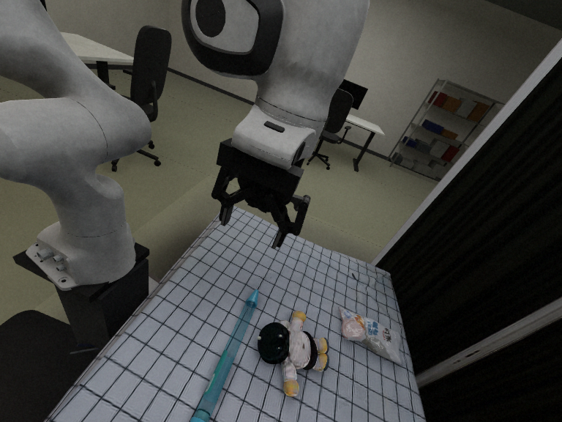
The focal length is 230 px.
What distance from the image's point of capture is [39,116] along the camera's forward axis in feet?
0.992

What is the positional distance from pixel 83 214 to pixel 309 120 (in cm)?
44.6

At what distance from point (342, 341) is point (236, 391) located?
0.997 feet

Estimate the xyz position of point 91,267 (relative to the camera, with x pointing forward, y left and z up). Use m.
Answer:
(0.494, 0.413, -0.124)

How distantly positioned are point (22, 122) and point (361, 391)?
0.787 meters

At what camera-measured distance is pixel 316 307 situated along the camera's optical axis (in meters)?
0.681

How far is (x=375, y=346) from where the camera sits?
612 mm

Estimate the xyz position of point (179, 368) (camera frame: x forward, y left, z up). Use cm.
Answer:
(46.1, 20.6, -31.9)

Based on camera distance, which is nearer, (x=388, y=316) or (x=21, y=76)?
(x=21, y=76)

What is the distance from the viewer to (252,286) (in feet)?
2.191

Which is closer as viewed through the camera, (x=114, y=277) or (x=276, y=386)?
(x=276, y=386)

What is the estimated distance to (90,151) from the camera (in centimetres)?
35.8

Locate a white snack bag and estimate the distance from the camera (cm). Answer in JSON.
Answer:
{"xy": [381, 334], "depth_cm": 64.4}

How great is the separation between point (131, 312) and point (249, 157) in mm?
695

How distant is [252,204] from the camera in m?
0.340

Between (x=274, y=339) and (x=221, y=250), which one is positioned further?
(x=221, y=250)

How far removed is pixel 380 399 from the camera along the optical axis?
53.5 cm

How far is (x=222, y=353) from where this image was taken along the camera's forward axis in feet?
1.598
